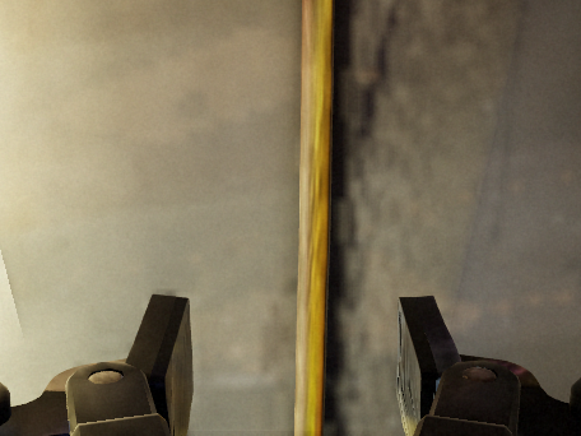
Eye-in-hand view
From the fingertips, the distance to the yellow pencil comes to 0.05 meters.
You point straight at the spot at (487, 103) after moving 0.05 meters right and 0.04 meters up.
In tool coordinates, the vertical delta from the gripper's pointing axis to the spot at (379, 45) is 0.05 meters up.
The lateral move that lines the hand up with the spot at (379, 45) is 0.02 meters right.
